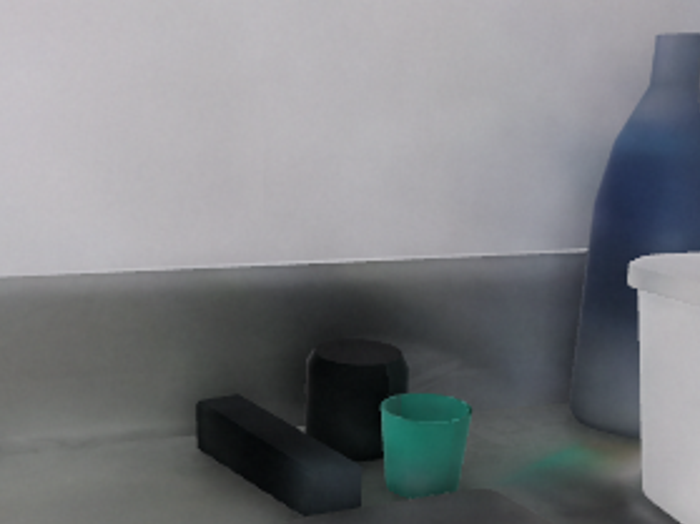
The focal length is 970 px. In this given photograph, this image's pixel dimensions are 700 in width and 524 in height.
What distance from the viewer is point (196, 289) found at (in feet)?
2.084

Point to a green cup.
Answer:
[440,434]

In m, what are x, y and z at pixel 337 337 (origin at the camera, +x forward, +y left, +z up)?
(0.674, 0.009, -0.053)

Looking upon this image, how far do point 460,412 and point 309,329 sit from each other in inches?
5.19

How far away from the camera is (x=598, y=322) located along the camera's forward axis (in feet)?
2.209

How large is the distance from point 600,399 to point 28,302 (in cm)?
38.9

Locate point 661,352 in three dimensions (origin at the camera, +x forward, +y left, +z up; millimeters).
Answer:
(548, -172, -51)

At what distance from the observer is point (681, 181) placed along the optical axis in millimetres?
636

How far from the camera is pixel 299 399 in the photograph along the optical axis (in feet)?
2.209

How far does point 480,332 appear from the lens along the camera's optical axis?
70.9cm

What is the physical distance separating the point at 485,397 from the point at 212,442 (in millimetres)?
221

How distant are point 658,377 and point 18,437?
0.396 meters

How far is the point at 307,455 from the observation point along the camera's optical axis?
542 millimetres

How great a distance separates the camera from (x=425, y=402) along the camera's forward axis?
59.8cm

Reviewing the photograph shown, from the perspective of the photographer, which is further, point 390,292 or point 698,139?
point 390,292

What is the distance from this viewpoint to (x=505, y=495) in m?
0.573
